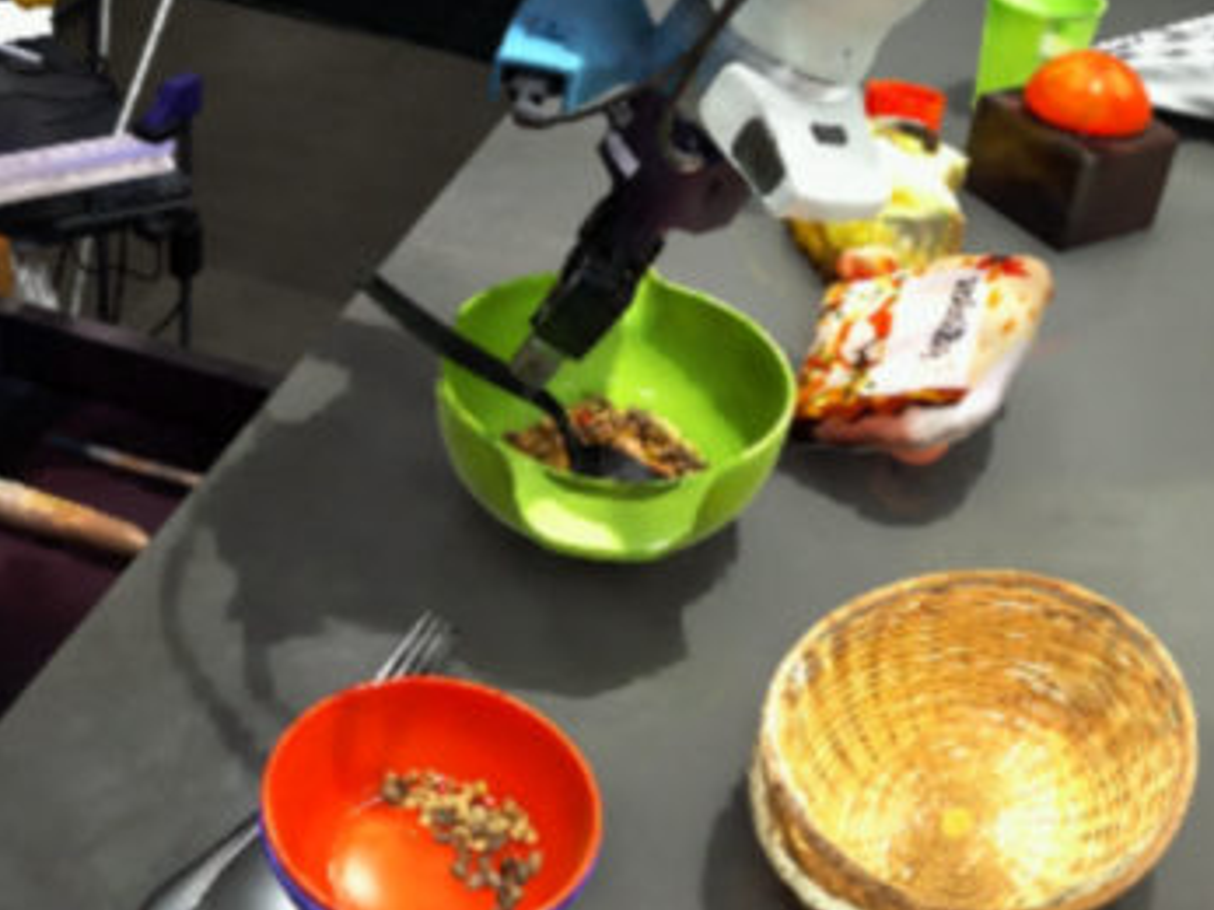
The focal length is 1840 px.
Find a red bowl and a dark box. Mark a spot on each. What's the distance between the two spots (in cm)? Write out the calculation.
Red bowl: pixel (484, 736), depth ≈ 80.7 cm
Dark box: pixel (1100, 152), depth ≈ 125.1 cm
Difference in the image plane ≈ 50.1 cm
Depth difference = 125.1 - 80.7 = 44.4 cm
Straight-line distance = √(difference in the image plane² + depth difference²) = √(50.1² + 44.4²) = 66.9 cm
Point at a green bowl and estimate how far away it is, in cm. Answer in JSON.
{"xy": [697, 390], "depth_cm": 103.2}
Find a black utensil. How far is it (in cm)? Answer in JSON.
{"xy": [411, 316], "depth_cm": 94.4}
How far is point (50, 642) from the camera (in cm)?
103.7
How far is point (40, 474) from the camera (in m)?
1.158
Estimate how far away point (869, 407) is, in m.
1.011
